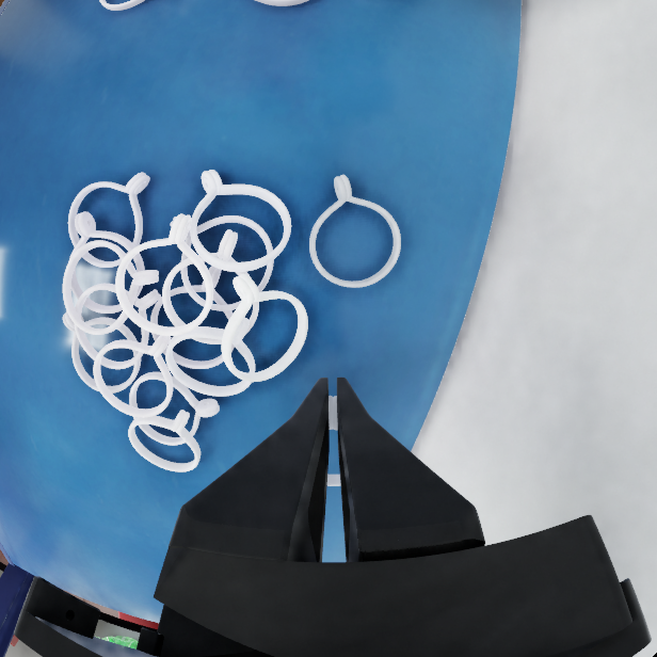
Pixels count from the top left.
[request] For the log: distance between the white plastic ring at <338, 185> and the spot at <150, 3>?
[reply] ~16.9 cm
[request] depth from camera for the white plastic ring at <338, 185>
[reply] ~13.5 cm
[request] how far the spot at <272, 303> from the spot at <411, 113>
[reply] ~12.5 cm
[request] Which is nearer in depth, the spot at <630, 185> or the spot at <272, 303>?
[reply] the spot at <630, 185>
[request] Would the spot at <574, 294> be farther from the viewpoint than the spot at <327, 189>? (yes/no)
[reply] no
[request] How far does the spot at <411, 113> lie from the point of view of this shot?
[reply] ~14.0 cm
